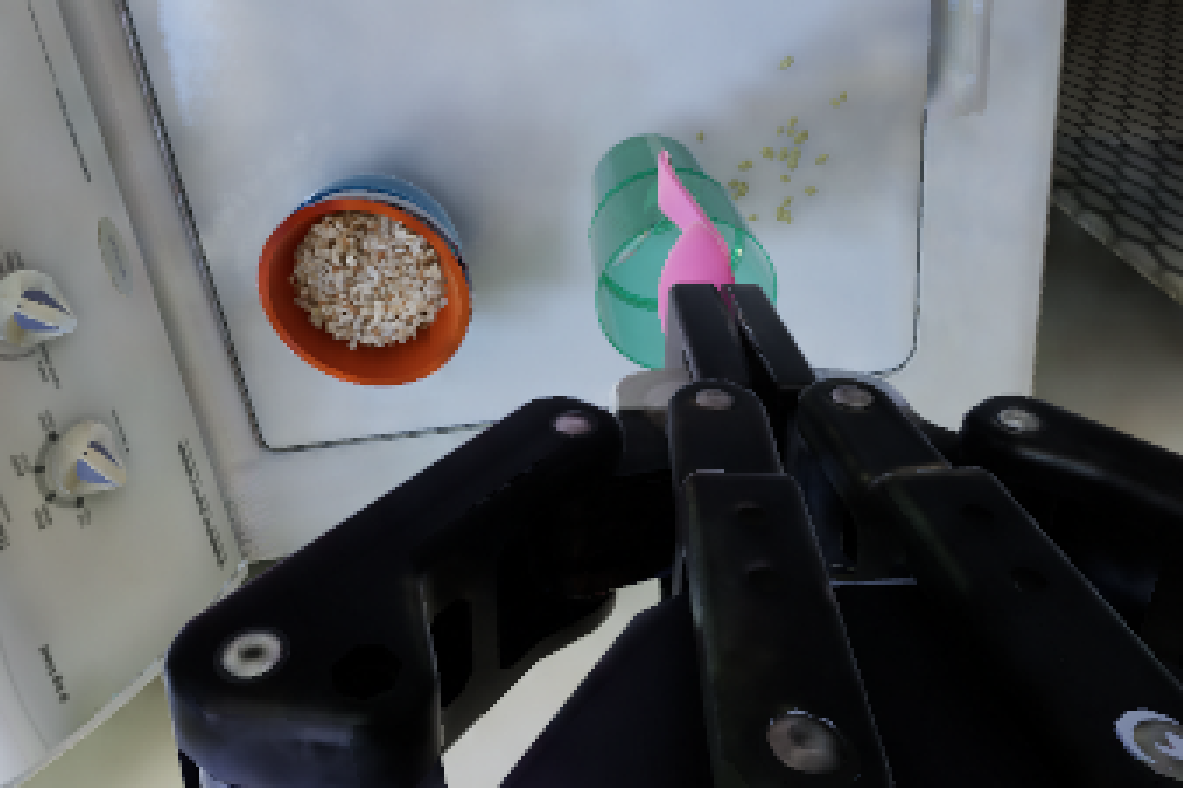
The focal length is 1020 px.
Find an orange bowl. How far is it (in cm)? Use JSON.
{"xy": [376, 365], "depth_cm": 58.6}
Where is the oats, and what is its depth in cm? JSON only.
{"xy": [383, 267], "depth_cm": 57.1}
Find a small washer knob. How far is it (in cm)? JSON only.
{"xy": [15, 316], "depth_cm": 51.3}
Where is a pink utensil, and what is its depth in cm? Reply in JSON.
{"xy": [694, 243], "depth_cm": 18.6}
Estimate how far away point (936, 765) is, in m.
0.079
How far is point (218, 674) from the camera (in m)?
0.084
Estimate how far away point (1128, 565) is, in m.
0.119
